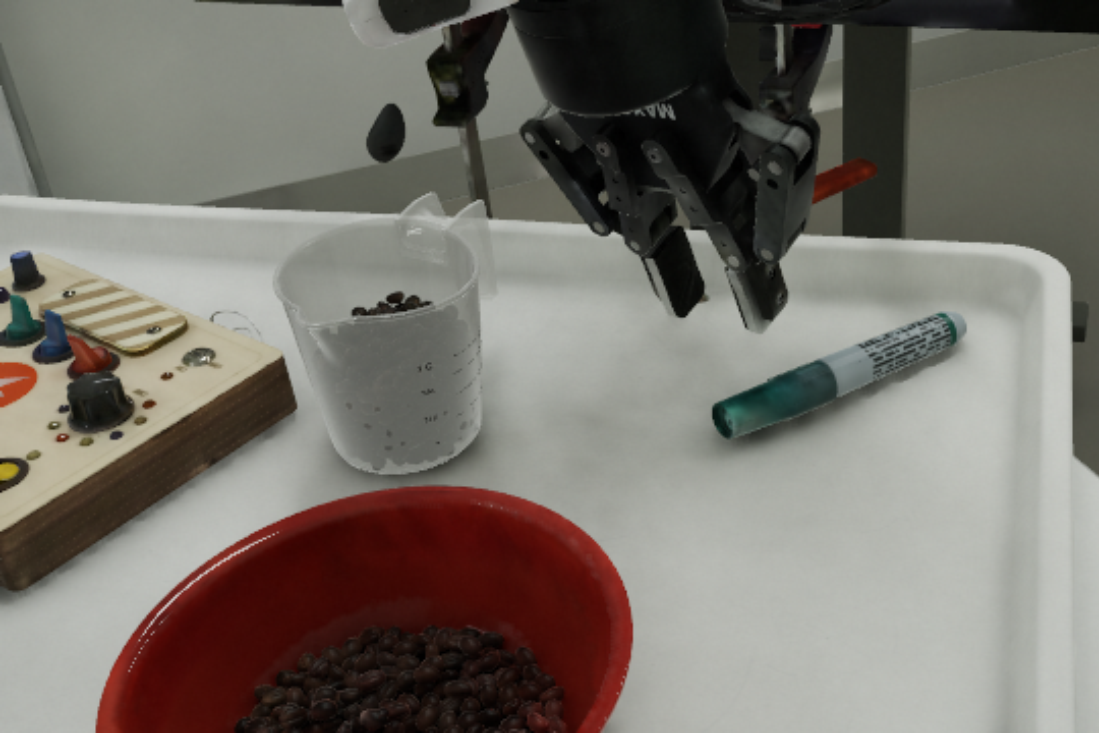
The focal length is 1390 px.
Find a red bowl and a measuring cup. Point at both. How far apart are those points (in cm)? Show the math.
Red bowl: pixel (218, 632), depth ≈ 47.0 cm
Measuring cup: pixel (406, 373), depth ≈ 56.3 cm
Gap in the image plane ≈ 9.9 cm
Depth gap = 56.3 - 47.0 = 9.3 cm
Distance = √(gap in the image plane² + depth gap²) = √(9.9² + 9.3²) = 13.6 cm
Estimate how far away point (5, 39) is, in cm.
208.5
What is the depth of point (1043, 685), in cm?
44.0
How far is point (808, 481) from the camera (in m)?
0.576
